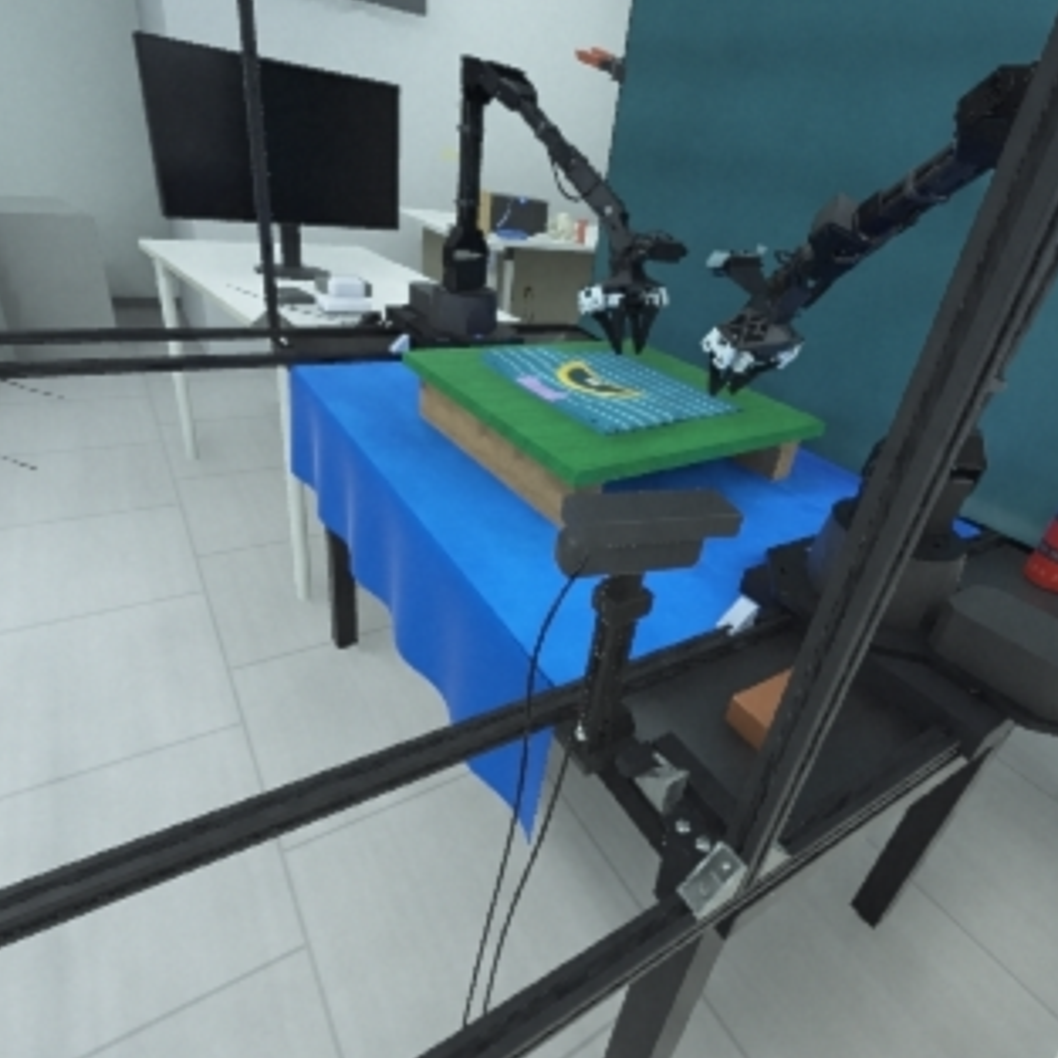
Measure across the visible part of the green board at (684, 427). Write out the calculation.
Real size ~ 52.5 cm
Edge pixels: (453, 439), (820, 421)
Size in the image = sqrt((820 - 453)**2 + (439 - 421)**2) = 367 px
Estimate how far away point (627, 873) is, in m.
1.172
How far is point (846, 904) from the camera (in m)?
1.179
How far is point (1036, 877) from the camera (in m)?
1.283
